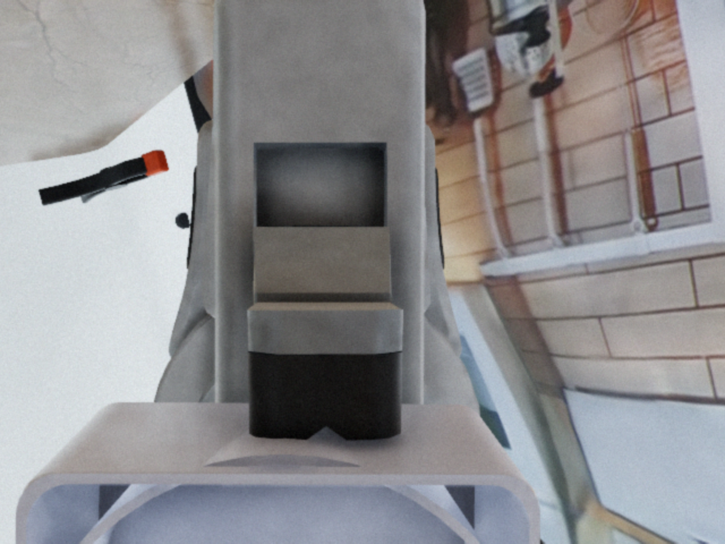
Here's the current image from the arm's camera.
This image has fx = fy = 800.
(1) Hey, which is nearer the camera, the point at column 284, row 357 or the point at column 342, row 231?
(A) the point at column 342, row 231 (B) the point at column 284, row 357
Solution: (B) the point at column 284, row 357
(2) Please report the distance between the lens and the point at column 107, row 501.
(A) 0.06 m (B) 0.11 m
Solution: (B) 0.11 m
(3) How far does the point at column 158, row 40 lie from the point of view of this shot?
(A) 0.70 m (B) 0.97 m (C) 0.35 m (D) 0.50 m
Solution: (D) 0.50 m
